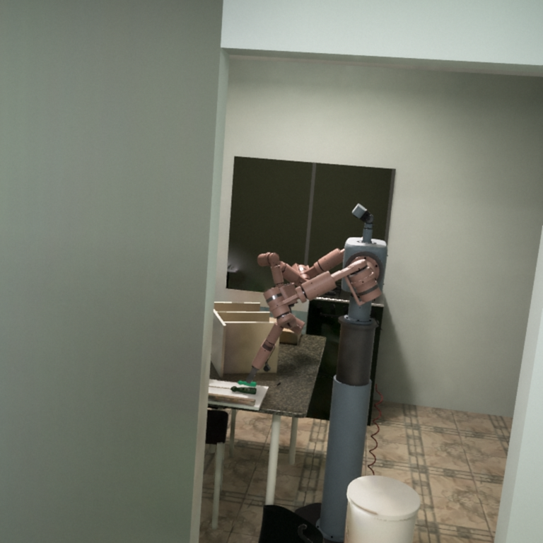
Is pixel (307, 528) less than 2 m away from where the picture was taken? Return a boolean. Answer: False
Let me know the depth of the chair @ (215, 425). (in m) Leave out the unit. Answer: 3.2
Of the two, pixel (247, 343) and pixel (313, 18), which one is farther back? Answer: pixel (247, 343)
If I'm looking through this camera, how far away is pixel (516, 15) in m? Leave out the unit. Answer: 1.7
Camera-to-pixel (324, 388) range in m? Leave out the unit. Answer: 4.5
